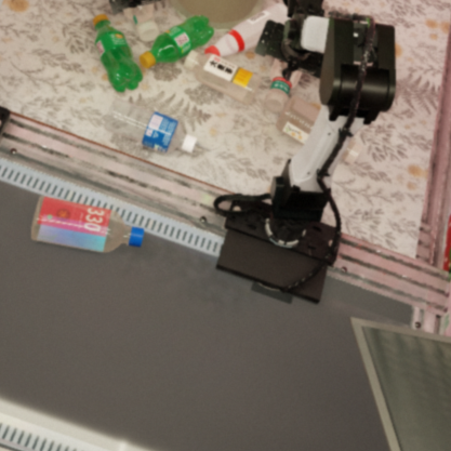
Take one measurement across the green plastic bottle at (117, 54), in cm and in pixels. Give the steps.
True size: about 5.9 cm
Endpoints: (101, 63), (130, 48)
Apparent size = sqrt((130 - 101)^2 + (63 - 48)^2) = 33 px
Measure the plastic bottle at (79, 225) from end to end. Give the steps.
True size: about 15.2 cm
Endpoints: (33, 216), (129, 236)
Apparent size = sqrt((129 - 33)^2 + (236 - 216)^2) = 98 px
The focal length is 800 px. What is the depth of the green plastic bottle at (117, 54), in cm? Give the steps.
Depth = focal length * true size / apparent size = 800 * 5.9 / 33 = 143.0 cm
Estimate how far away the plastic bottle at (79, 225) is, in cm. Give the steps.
Depth = focal length * true size / apparent size = 800 * 15.2 / 98 = 124.1 cm
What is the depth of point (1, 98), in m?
1.43
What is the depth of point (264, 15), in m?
1.62
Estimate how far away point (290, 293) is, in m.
1.34
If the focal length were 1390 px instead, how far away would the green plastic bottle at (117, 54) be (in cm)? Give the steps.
Depth = focal length * true size / apparent size = 1390 * 5.9 / 33 = 248.5 cm
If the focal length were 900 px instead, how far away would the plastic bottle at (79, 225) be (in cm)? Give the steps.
Depth = focal length * true size / apparent size = 900 * 15.2 / 98 = 139.6 cm
